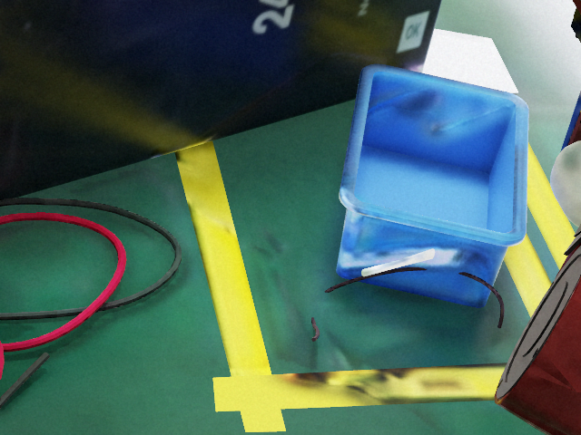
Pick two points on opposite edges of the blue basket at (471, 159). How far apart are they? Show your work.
Actual size ≈ 10.0 cm
Edge pixels: (343, 170), (527, 203)
Size in pixels = sqrt((527 - 343)^2 + (203 - 170)^2) = 187 px
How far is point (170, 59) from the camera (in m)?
0.950
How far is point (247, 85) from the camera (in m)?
1.005
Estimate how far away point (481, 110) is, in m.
1.019
